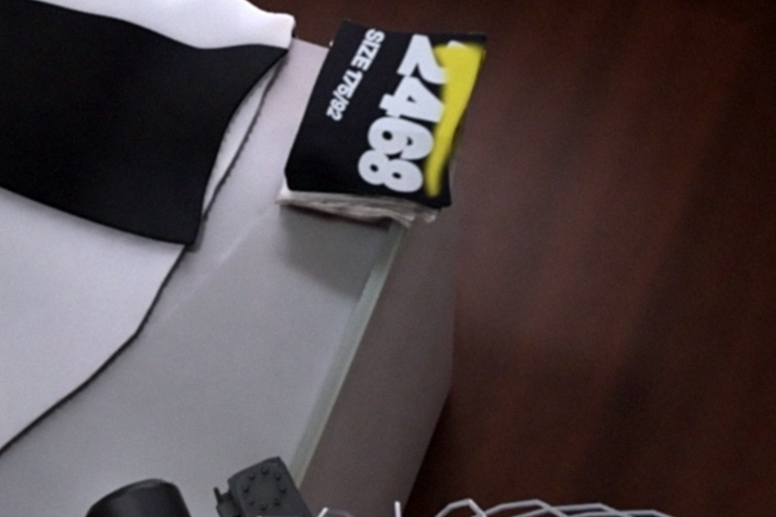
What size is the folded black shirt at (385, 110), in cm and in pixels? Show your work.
Physical size ≈ 13.4 cm
Edge pixels: (310, 95), (457, 126)
Apparent size = √((457 − 310)² + (126 − 95)²) = 150 px
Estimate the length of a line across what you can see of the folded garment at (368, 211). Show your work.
Physical size ≈ 9.2 cm
Edge pixels: (312, 203), (415, 218)
Apparent size = √((415 − 312)² + (218 − 203)²) = 104 px
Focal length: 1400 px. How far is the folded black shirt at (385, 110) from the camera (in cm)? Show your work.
Distance from the camera = focal length × physical size ÷ apparent size = 1400 × 13.4 ÷ 150 = 125.1 cm
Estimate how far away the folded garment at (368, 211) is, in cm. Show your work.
Distance from the camera = focal length × physical size ÷ apparent size = 1400 × 9.2 ÷ 104 = 123.8 cm
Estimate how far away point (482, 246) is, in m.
1.994
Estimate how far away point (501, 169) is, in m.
2.044
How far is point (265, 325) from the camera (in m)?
1.177
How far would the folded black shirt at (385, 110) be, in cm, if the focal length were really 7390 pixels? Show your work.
Distance from the camera = focal length × physical size ÷ apparent size = 7390 × 13.4 ÷ 150 = 660.2 cm
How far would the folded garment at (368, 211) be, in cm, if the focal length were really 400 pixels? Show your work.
Distance from the camera = focal length × physical size ÷ apparent size = 400 × 9.2 ÷ 104 = 35.4 cm
